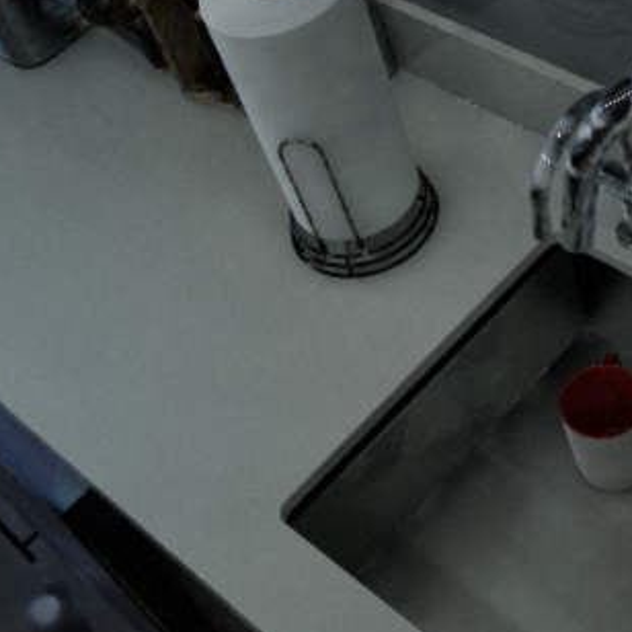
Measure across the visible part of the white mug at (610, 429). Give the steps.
Physical size: about 13.3 cm
Opposite edges: (590, 367), (630, 486)
Size in the image = sqrt((630 - 590)^2 + (486 - 367)^2) = 126 px
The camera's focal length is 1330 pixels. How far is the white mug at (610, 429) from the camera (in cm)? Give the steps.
Depth = focal length * physical size / size in the image = 1330 * 13.3 / 126 = 140.4 cm
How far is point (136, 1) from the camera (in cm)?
158.3
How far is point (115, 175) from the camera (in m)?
1.566
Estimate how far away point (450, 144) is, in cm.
148.7
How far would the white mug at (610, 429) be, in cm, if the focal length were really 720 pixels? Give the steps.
Depth = focal length * physical size / size in the image = 720 * 13.3 / 126 = 76.0 cm
